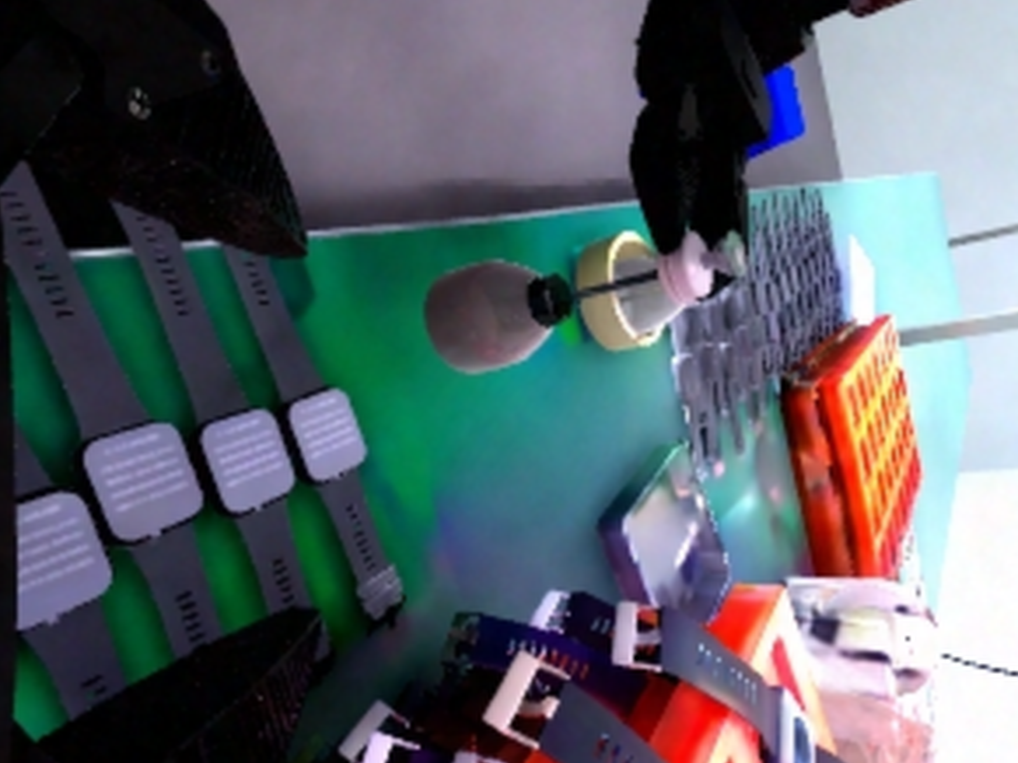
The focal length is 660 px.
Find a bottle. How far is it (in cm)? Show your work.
Pixel: (491, 316)
Edges: (482, 262), (516, 363)
Size in the image = sqrt((516 - 482)^2 + (363 - 262)^2) = 107 px
Actual size ≈ 6.2 cm
Distance from the camera = focal length * actual size / size in the image = 660 * 6.2 / 107 = 38.2 cm
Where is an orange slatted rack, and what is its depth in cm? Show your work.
Pixel: (865, 411)
Edges: (852, 343), (895, 573)
Size in the image = sqrt((895 - 852)^2 + (573 - 343)^2) = 234 px
Actual size ≈ 36.6 cm
Distance from the camera = focal length * actual size / size in the image = 660 * 36.6 / 234 = 103.2 cm
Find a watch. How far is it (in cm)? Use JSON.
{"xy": [124, 502], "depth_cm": 25.2}
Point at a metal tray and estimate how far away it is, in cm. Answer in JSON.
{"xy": [669, 565], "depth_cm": 61.4}
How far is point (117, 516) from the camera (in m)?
0.25
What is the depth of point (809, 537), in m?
0.96
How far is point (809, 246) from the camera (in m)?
1.16
